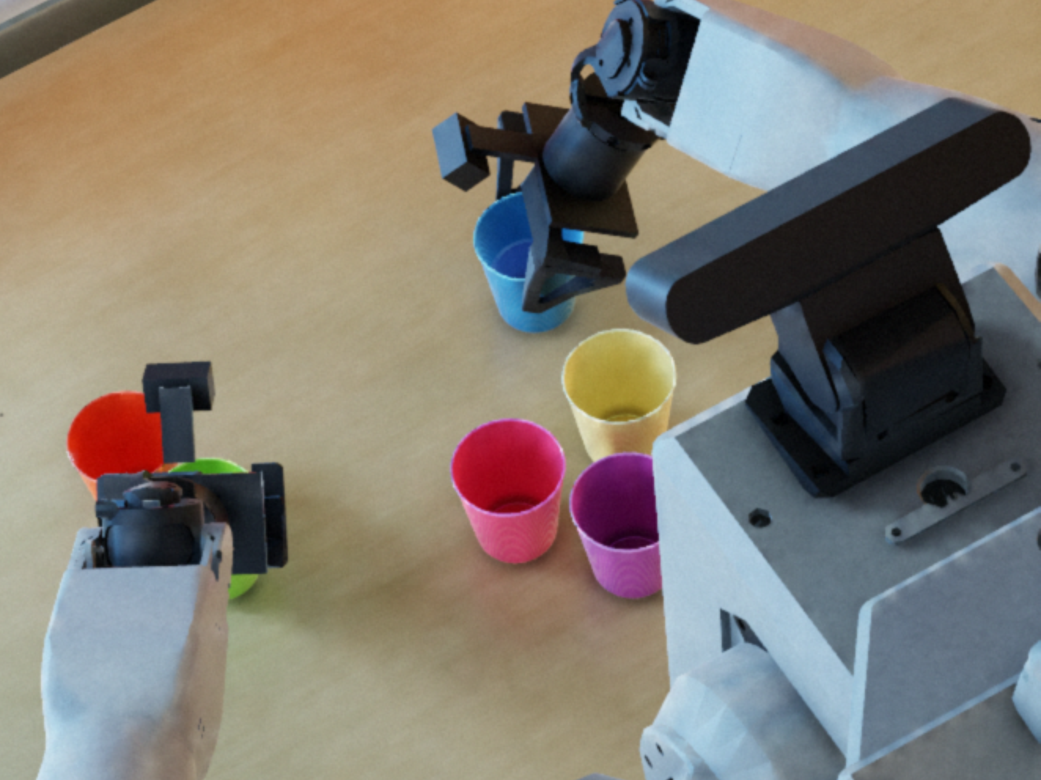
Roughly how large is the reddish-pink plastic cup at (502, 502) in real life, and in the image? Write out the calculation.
True size ≈ 9.7 cm
Endpoints: (495, 558), (515, 418)
Apparent size = √((515 − 495)² + (558 − 418)²) = 141 px
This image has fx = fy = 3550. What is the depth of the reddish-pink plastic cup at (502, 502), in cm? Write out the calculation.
Depth = focal length × true size ÷ apparent size = 3550 × 9.7 ÷ 141 = 244.2 cm
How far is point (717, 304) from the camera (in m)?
1.457
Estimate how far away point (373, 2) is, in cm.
267.4
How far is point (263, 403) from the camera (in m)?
2.486
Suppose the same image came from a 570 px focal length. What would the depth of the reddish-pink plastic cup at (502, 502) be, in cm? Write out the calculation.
Depth = focal length × true size ÷ apparent size = 570 × 9.7 ÷ 141 = 39.2 cm
